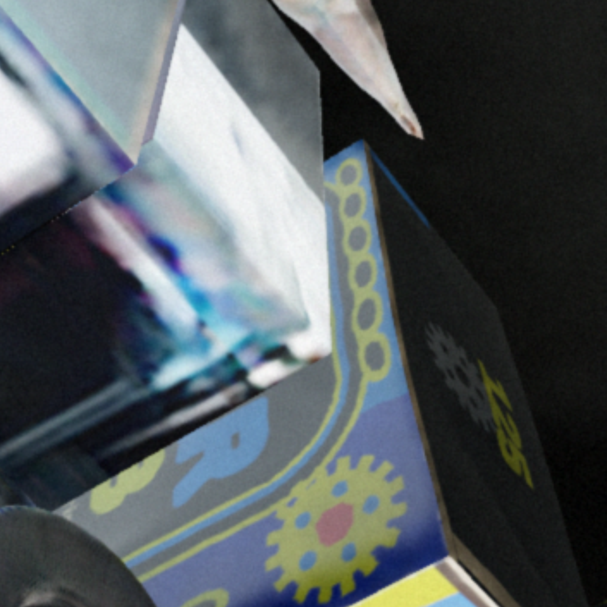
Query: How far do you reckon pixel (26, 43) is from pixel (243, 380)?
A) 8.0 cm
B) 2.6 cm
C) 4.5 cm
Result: A
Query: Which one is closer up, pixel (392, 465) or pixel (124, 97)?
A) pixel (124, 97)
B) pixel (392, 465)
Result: A
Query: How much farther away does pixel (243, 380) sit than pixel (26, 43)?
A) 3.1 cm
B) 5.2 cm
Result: B
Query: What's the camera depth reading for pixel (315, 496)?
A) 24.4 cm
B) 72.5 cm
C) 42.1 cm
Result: A
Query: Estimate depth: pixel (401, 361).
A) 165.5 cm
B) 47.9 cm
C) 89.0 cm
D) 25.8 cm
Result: D
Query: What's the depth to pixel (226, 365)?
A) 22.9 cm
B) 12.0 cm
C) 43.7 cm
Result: A
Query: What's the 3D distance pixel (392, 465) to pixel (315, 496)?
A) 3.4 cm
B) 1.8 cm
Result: B
